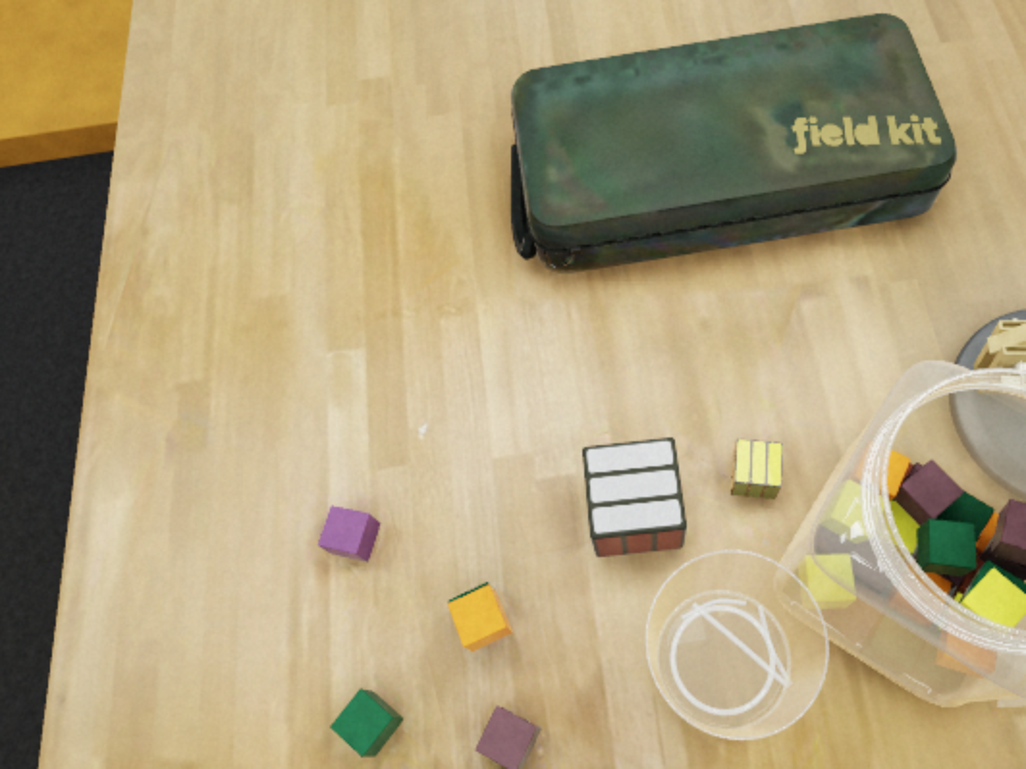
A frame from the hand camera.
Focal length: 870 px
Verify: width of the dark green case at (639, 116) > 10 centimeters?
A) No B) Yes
B) Yes
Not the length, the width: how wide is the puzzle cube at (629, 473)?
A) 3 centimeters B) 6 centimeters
B) 6 centimeters
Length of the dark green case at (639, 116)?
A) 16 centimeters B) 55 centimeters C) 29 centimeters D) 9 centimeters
C) 29 centimeters
